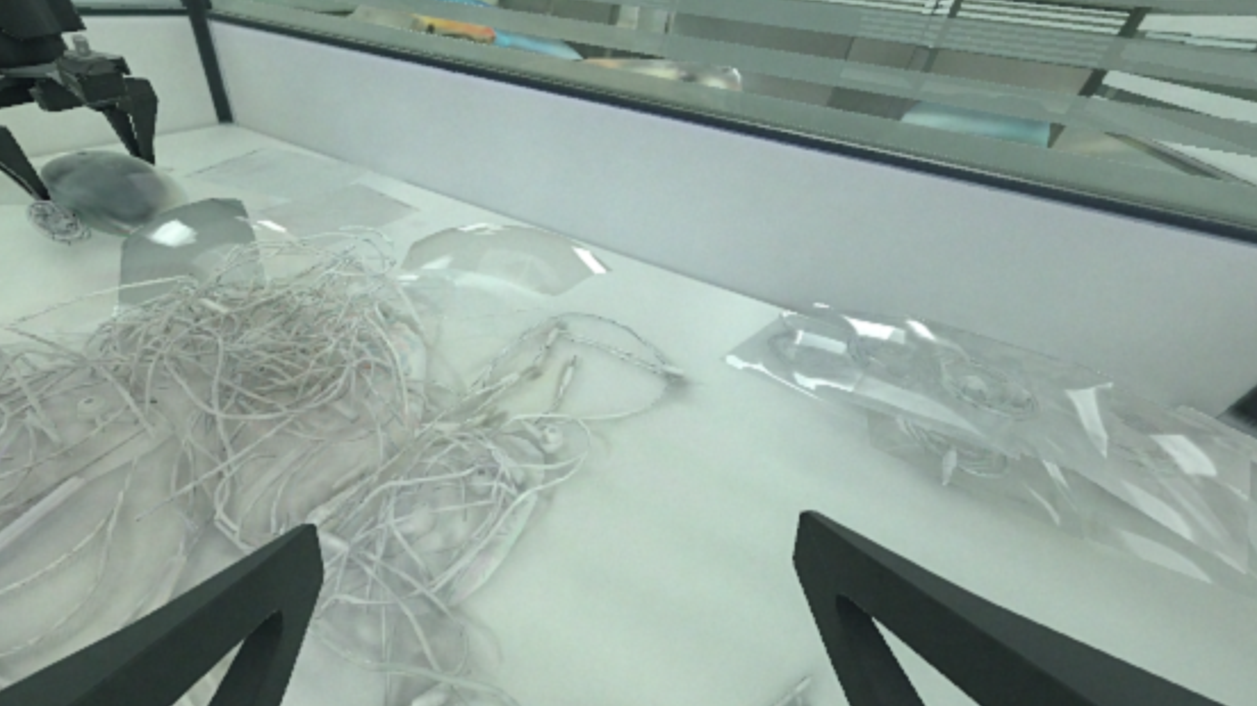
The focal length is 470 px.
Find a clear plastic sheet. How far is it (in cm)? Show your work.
Location: (524, 265)
Opposite edges: (419, 240), (602, 271)
Span in pixels = √((602 − 419)² + (271 − 240)²) = 186 px
Real span ≈ 16.2 cm
Depth = focal length × real span ÷ span in pixels = 470 × 16.2 ÷ 186 = 40.9 cm
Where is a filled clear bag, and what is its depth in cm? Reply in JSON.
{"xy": [1064, 420], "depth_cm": 23.6}
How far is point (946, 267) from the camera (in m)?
0.332
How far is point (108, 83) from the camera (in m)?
0.319
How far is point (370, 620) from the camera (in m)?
0.182
